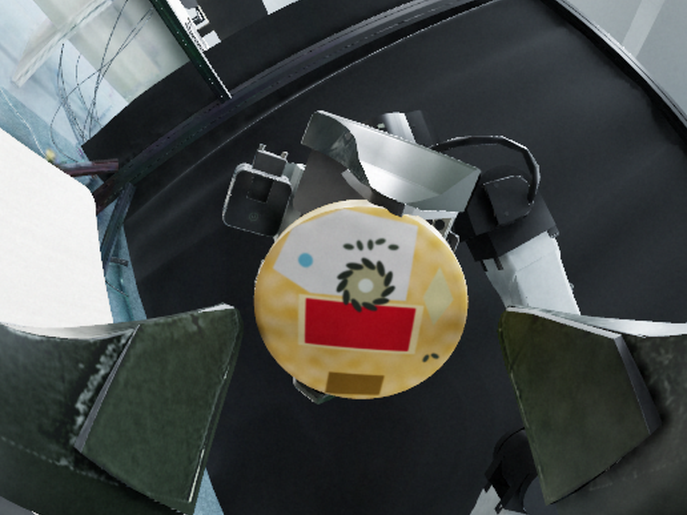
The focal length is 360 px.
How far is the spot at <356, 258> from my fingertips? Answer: 1.6 cm
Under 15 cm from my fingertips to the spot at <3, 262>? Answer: no
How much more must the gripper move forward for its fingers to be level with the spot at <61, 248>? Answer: 15.8 cm
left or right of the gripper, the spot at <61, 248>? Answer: left
